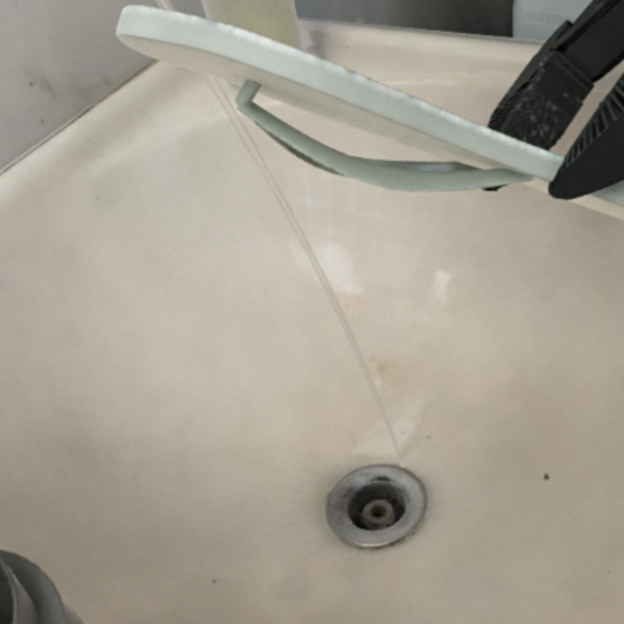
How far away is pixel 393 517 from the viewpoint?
22.76 inches

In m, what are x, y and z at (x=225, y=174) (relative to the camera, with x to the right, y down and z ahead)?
(-0.060, -0.097, 0.647)

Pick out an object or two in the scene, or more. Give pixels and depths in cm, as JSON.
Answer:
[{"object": "flip flop", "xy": [506, 161], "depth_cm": 35.6}]

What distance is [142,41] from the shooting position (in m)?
0.33

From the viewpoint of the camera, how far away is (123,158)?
0.61 meters

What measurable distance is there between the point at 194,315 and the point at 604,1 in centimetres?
34.2

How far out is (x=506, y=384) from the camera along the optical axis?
1.951ft

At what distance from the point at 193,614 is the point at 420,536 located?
143 millimetres

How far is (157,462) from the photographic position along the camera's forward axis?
0.58 metres

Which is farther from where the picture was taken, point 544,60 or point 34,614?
point 544,60

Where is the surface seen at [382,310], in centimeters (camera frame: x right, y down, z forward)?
(5.0, -0.1, 65.1)

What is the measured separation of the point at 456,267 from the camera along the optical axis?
0.64 m

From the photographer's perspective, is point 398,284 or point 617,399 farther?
point 398,284

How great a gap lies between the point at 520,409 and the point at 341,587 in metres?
0.16

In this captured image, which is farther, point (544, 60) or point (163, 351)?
point (163, 351)

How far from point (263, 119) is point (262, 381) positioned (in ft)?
0.97

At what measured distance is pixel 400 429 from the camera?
0.61m

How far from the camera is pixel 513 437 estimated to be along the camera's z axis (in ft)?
1.88
